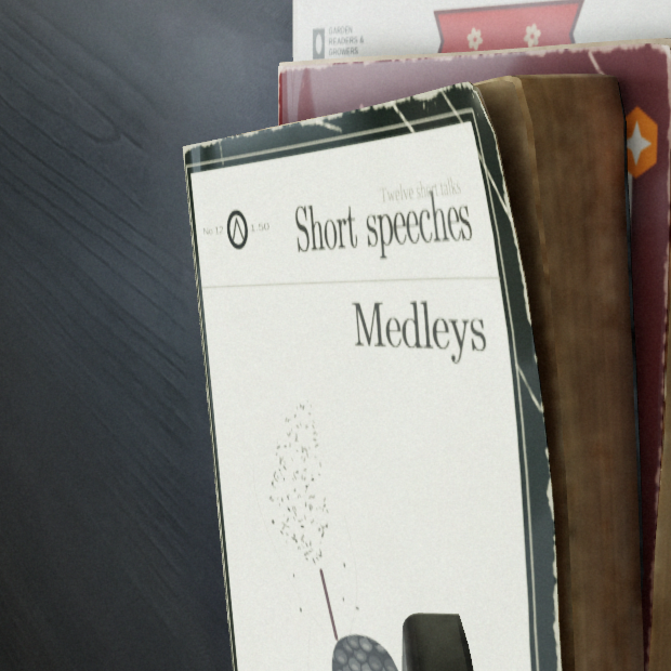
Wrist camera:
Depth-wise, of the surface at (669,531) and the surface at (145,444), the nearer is the surface at (669,531).
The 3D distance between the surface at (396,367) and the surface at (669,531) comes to 5.4 cm.
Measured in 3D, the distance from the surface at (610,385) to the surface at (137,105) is 21.1 cm.
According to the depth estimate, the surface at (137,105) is 37.3 cm from the camera.
